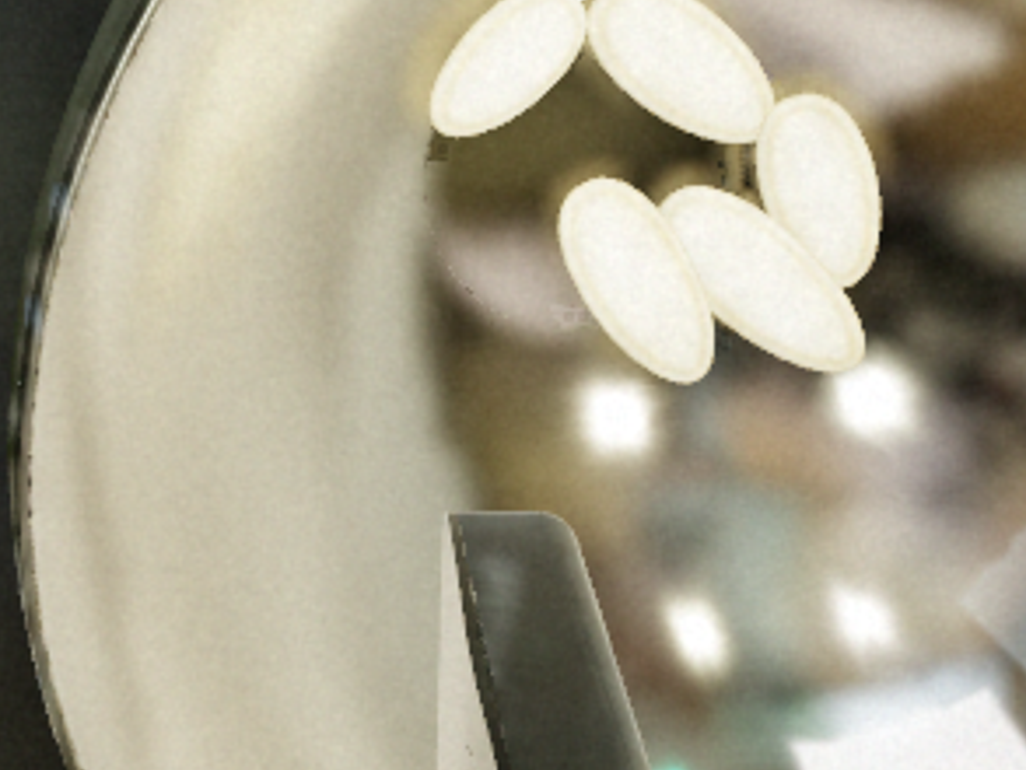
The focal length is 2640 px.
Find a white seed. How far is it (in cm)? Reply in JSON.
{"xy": [646, 316], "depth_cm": 23.0}
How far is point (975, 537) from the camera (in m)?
0.229
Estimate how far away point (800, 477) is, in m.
0.234
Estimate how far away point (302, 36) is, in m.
0.211
